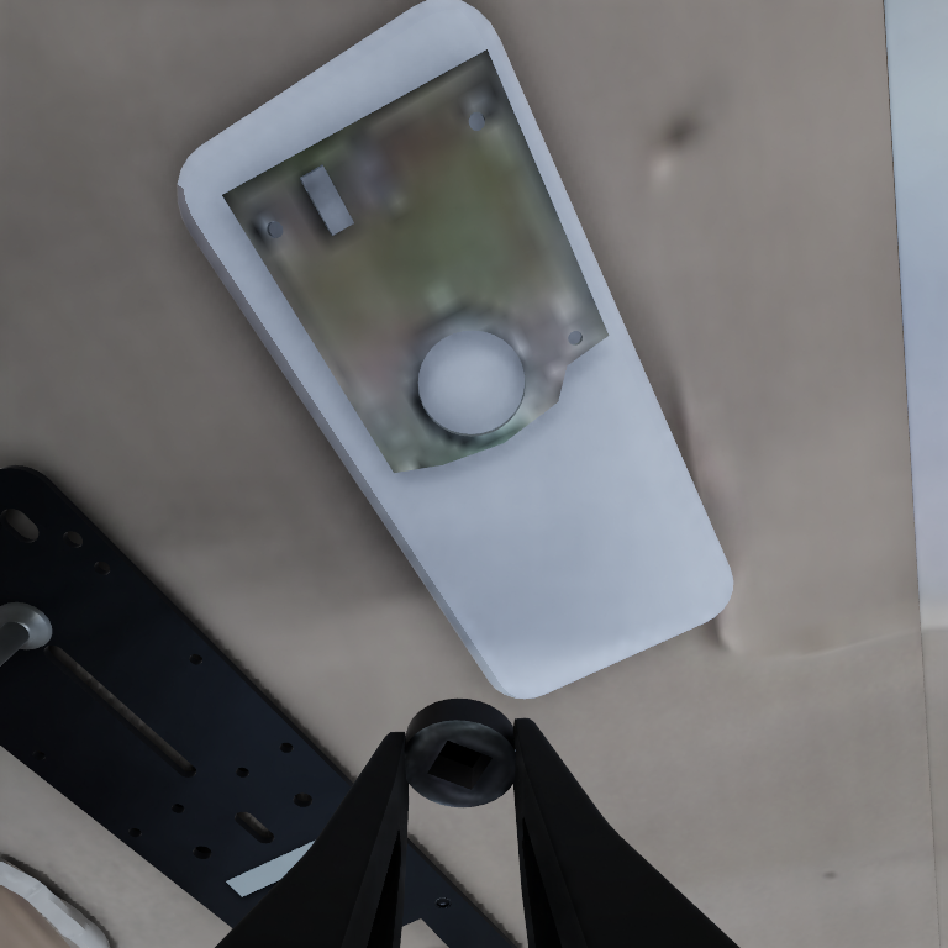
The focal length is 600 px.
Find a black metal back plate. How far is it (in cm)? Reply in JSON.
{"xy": [67, 609], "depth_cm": 15.9}
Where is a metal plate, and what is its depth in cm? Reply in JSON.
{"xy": [474, 246], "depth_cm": 10.6}
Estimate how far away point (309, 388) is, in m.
0.12
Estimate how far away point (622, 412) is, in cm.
12.4
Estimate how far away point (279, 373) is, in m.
0.14
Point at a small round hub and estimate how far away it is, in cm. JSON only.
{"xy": [478, 769], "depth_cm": 10.5}
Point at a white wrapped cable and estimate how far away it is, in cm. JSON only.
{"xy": [24, 885], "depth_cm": 19.6}
